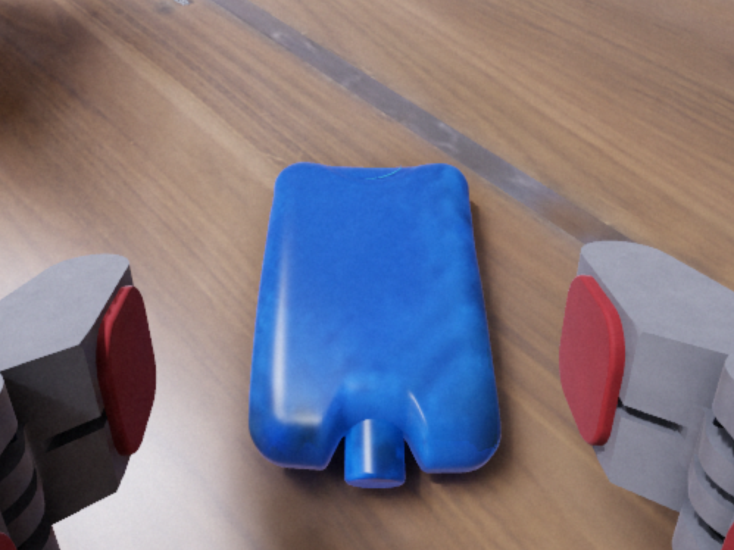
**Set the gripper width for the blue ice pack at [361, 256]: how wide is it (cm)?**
Approximately 8.6 centimetres.

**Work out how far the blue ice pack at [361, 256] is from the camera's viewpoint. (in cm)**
It's roughly 20.3 centimetres from the lens.

